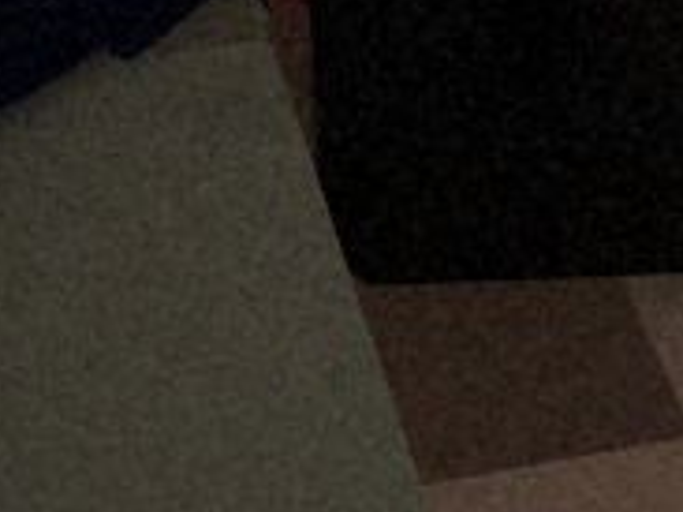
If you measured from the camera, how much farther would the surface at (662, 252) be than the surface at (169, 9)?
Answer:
69 cm
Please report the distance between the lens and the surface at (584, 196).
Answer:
247 cm
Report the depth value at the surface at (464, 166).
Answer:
243 cm
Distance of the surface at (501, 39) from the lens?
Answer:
259 cm
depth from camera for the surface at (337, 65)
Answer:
255 cm
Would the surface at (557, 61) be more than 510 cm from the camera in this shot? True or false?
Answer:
False
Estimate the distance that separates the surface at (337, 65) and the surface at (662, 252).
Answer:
48 cm
